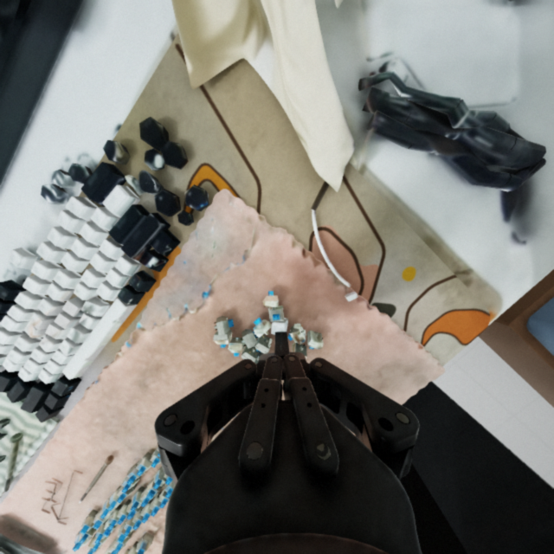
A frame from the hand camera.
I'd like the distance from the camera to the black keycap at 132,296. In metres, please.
~0.160 meters.
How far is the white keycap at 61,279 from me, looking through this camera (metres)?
~0.159 meters.
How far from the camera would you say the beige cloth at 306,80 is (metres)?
~0.087 meters.
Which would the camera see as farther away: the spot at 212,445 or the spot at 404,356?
The spot at 404,356.
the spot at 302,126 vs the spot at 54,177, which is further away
The spot at 54,177.
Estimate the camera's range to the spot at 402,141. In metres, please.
~0.139 meters.
